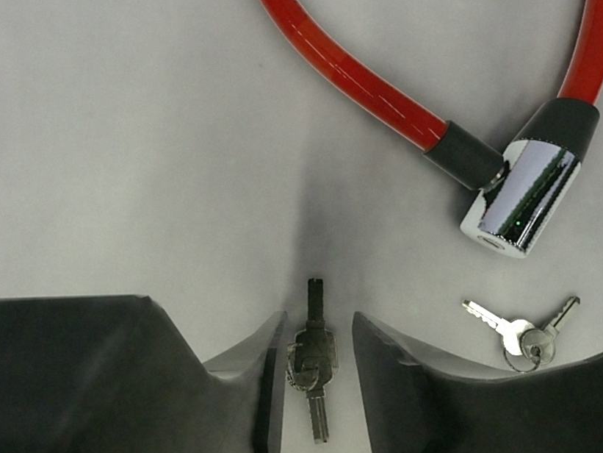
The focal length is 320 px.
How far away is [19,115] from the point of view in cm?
14.0

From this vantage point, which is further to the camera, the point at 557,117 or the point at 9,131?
the point at 9,131

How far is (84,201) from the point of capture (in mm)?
141

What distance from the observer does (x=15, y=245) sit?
0.141 meters

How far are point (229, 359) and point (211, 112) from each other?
108mm

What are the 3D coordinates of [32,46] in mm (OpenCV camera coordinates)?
(-118, -79, 139)

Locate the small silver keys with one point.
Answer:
(514, 335)

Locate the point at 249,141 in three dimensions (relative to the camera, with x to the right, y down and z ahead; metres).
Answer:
(-0.023, -0.038, 0.141)

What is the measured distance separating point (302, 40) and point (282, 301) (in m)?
0.108

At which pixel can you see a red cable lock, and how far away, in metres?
(564,126), 0.117 metres

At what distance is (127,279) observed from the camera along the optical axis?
14.2 cm

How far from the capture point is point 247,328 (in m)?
0.143

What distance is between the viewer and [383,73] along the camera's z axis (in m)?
0.140

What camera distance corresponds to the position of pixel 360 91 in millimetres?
123

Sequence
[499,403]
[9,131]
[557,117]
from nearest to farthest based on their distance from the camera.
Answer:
[499,403] → [557,117] → [9,131]

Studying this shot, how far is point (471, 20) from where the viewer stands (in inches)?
5.49

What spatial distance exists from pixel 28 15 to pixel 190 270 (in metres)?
0.132

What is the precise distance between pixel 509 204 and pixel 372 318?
0.215 ft

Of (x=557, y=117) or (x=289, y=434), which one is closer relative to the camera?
(x=557, y=117)
